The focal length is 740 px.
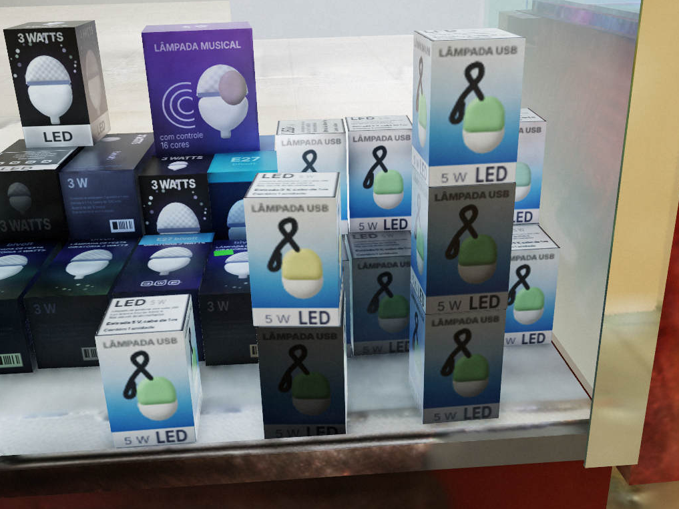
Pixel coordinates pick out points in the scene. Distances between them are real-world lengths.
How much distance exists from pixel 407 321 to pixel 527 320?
108 millimetres

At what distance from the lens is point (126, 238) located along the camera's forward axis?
746mm

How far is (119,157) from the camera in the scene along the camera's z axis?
76.3cm

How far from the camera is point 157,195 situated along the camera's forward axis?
740 millimetres

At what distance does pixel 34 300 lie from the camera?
0.626 metres

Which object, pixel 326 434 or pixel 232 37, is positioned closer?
pixel 326 434

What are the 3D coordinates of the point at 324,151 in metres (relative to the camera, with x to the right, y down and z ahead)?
(-0.013, -0.089, 0.646)

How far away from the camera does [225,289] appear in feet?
2.078

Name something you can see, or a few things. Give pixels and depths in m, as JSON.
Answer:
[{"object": "black bulb box", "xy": [55, 103], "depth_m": 0.775}, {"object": "purple lamp box", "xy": [221, 76], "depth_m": 0.771}, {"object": "led bulb box", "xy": [441, 386], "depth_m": 0.553}]

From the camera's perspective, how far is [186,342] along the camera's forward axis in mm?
529

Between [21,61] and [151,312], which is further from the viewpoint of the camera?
[21,61]

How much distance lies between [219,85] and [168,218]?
150 millimetres

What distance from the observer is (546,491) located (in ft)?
1.822

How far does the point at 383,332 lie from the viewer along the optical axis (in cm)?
65.3

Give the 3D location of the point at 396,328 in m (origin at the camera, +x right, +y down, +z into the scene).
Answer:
(0.050, 0.065, 0.652)

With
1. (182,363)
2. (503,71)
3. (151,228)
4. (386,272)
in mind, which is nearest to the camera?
(503,71)

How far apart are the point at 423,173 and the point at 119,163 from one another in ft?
1.209

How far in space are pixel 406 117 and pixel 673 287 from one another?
0.273m
